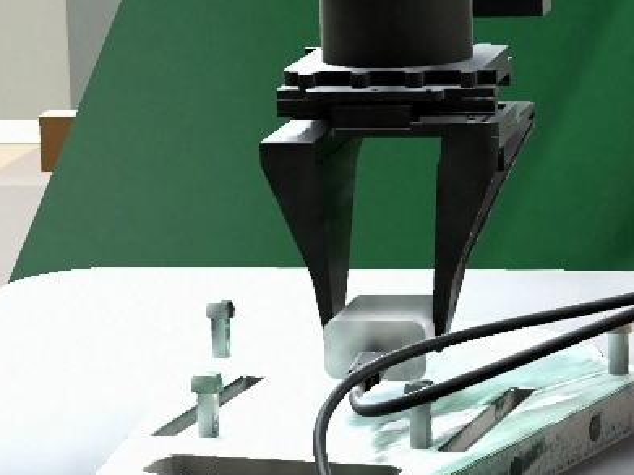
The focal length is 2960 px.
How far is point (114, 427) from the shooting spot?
3.830ft

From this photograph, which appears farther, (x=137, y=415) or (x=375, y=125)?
(x=137, y=415)

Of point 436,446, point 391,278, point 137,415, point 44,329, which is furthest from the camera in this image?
point 391,278

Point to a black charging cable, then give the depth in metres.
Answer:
[357,381], 1.015 metres

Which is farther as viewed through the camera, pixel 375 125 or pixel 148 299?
pixel 148 299

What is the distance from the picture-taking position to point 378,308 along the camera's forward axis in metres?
1.085

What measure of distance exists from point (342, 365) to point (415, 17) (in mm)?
130

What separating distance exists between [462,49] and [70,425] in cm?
22.3

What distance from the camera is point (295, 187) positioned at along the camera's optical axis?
1.077 metres

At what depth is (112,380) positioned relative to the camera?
1.251m

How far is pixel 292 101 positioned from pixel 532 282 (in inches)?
14.99

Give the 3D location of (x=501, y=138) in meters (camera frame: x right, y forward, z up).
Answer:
(0.067, 1.068, 0.036)

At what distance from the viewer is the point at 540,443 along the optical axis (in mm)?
1055

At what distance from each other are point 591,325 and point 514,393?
19.9 cm

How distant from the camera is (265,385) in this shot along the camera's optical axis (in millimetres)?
1137

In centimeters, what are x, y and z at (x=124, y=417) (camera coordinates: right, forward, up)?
(-7.7, 118.3, -7.2)

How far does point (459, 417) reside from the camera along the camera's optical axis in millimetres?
1076

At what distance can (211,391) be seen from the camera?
3.448ft
